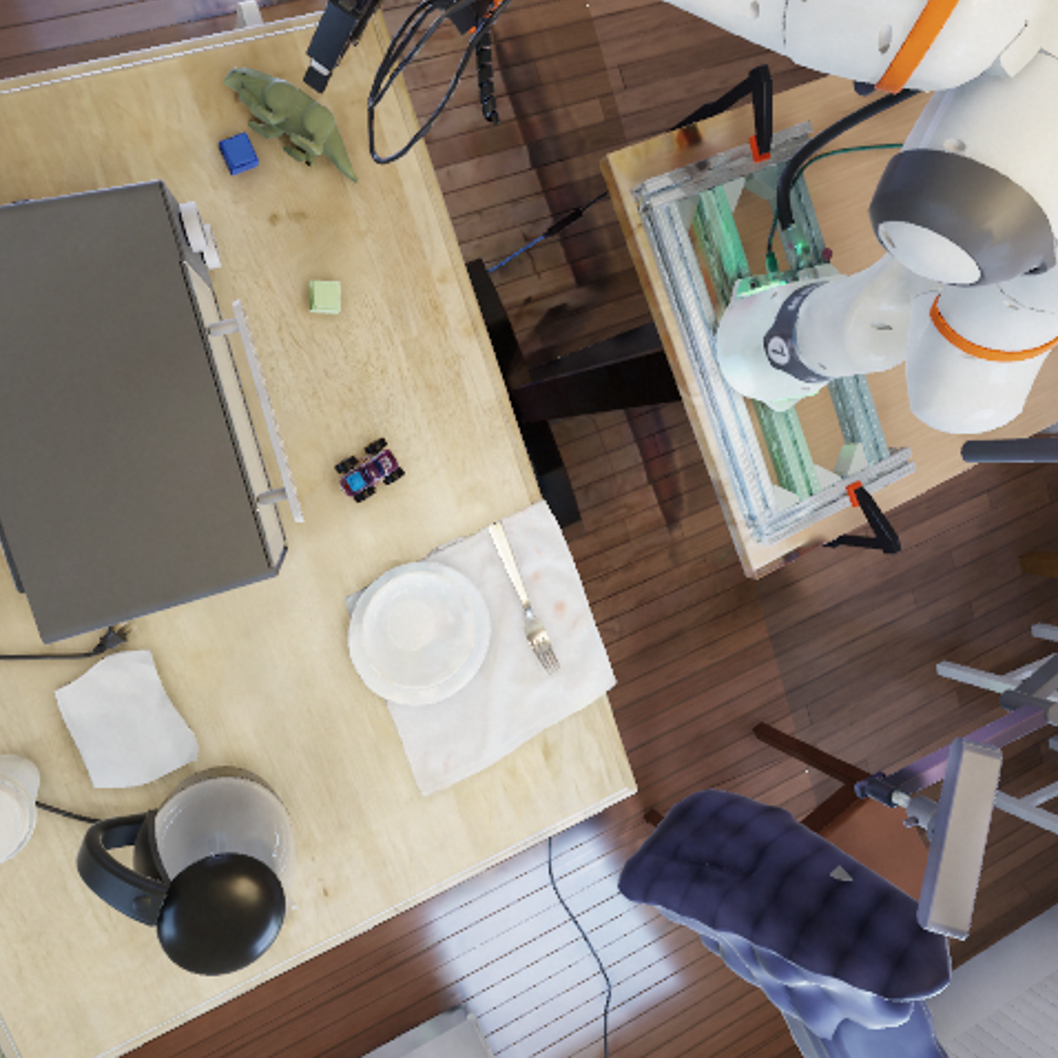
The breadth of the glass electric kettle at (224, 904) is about 0.176 meters.
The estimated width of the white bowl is 0.135 meters.
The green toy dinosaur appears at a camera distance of 0.888 meters.
